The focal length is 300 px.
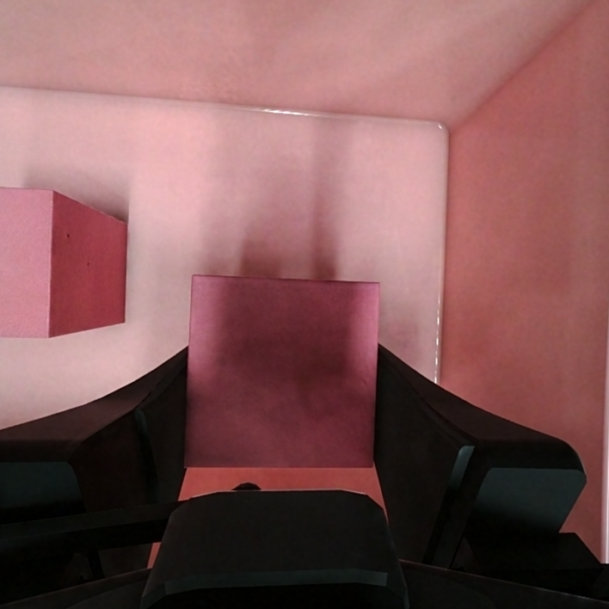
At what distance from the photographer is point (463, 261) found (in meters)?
0.172

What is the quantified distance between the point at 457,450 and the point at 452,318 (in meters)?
0.143

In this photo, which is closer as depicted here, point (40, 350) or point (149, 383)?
point (149, 383)

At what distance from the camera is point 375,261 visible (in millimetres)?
188

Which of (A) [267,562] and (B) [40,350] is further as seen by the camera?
(B) [40,350]

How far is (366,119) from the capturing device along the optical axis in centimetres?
18.5

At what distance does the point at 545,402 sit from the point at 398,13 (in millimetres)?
171

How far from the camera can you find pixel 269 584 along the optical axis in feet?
0.068

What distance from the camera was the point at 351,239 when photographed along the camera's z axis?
0.612 ft

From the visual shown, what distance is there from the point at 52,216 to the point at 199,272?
0.074 metres

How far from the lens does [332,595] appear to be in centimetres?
2.2

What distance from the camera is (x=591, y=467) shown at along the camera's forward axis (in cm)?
10.5

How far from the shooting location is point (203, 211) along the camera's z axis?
179mm

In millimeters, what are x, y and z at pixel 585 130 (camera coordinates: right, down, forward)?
(103, -64, 107)

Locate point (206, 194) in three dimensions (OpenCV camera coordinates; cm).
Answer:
(-6.0, -6.8, 17.9)

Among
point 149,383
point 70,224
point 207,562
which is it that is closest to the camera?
point 207,562

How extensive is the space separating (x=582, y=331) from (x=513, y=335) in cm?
3.0
